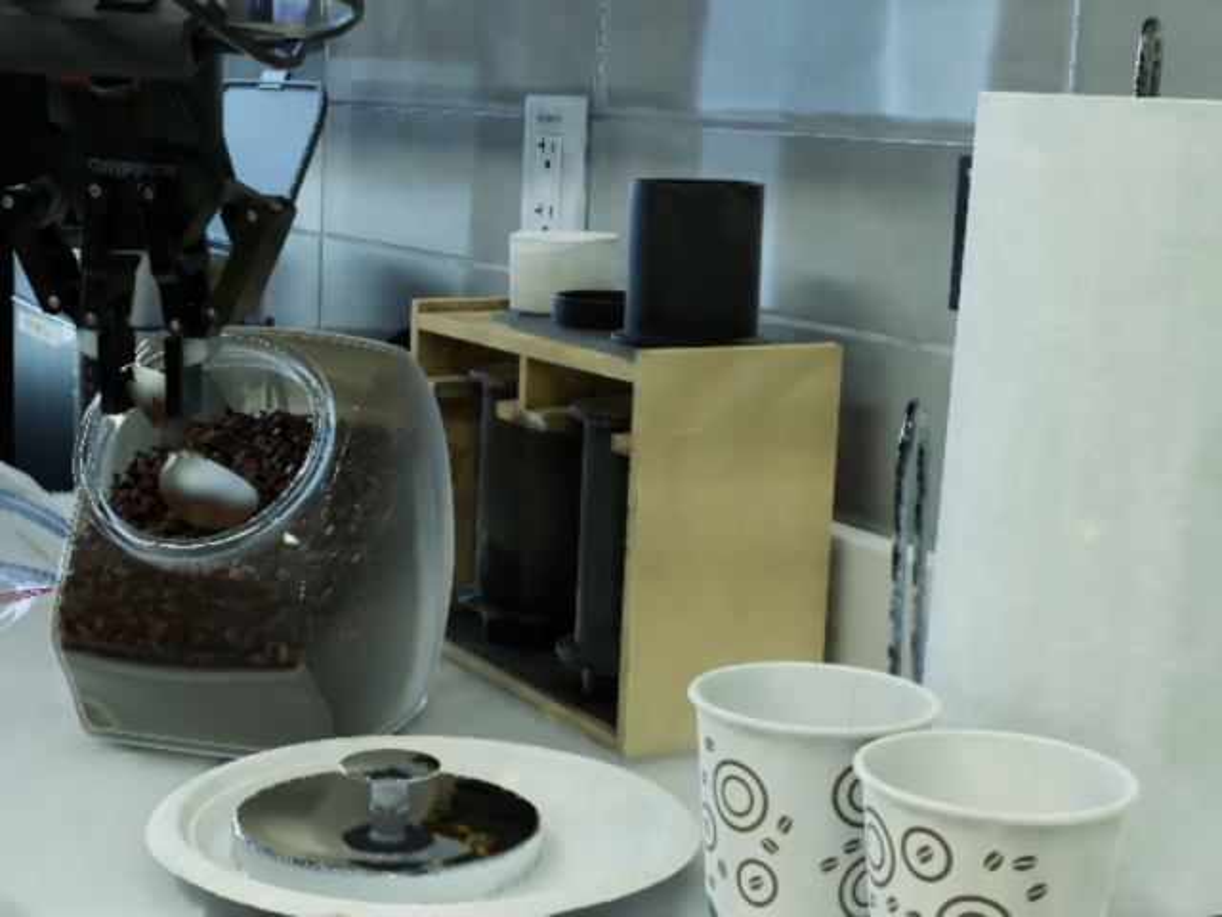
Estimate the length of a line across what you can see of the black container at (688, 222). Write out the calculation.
Real size ≈ 6.8 cm
Edge pixels: (626, 263), (761, 263)
Apparent size = 761 - 626 = 135 px
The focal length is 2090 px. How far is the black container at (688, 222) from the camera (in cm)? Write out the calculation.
Distance = focal length · real size / apparent size = 2090 · 6.8 / 135 = 105.3 cm
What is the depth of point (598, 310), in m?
1.102
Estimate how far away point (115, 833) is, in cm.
88.9
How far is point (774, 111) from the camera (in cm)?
113.1
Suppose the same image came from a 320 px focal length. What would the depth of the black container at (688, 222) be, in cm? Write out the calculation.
Distance = focal length · real size / apparent size = 320 · 6.8 / 135 = 16.1 cm
